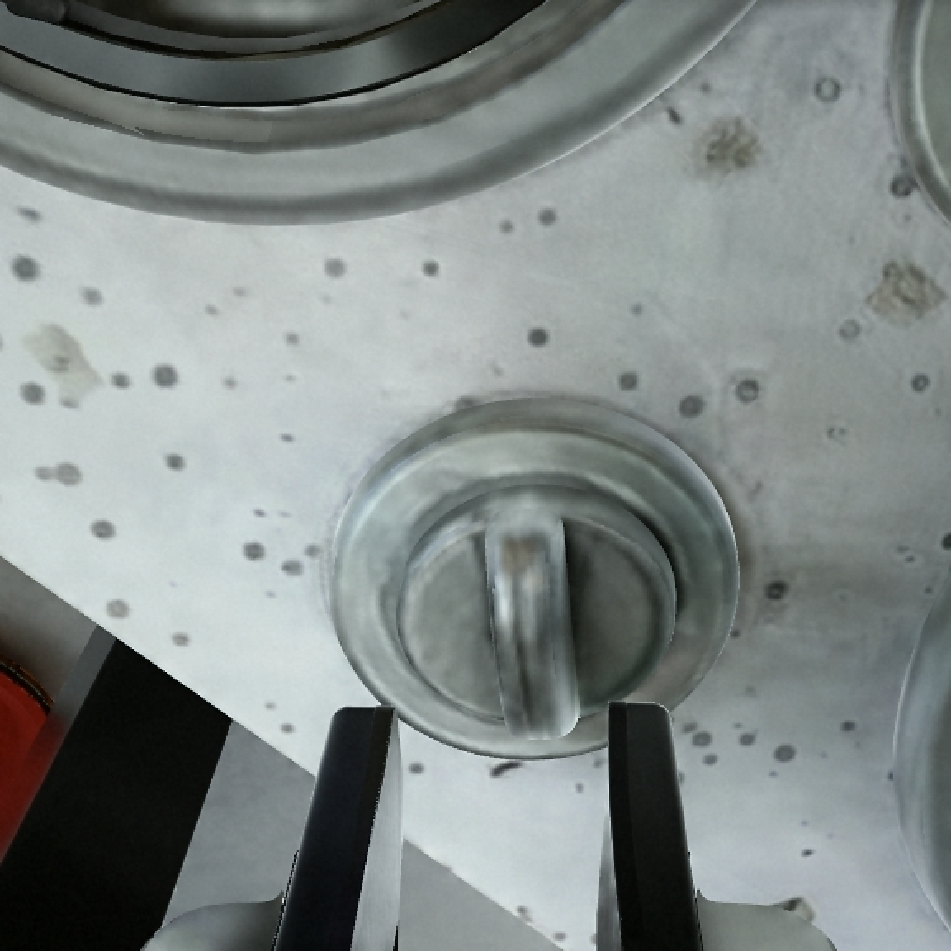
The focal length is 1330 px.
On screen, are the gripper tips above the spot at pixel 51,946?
Yes
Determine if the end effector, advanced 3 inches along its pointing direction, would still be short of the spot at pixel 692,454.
No
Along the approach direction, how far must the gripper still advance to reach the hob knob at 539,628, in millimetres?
15 millimetres
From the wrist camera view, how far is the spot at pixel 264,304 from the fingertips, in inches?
2.4 inches
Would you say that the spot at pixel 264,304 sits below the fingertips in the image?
No
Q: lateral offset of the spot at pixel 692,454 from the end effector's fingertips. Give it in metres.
0.023 metres right
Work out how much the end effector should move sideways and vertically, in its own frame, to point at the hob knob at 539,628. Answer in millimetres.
4 millimetres right and 10 millimetres up
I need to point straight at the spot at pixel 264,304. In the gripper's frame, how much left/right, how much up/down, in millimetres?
29 millimetres left and 42 millimetres up
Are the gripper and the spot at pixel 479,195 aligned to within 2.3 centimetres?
No
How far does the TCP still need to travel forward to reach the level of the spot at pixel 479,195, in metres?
0.036 metres
